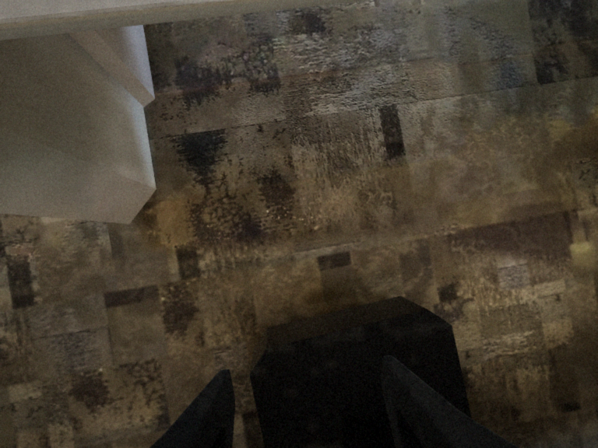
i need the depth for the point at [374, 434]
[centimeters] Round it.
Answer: 96 cm.
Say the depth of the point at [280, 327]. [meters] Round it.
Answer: 1.12 m.
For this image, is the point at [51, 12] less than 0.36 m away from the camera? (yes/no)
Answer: Yes.
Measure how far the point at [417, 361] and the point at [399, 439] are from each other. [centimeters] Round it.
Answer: 100 cm.
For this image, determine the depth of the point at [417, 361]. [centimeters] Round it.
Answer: 98 cm.
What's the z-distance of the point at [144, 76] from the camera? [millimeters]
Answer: 1098 mm.
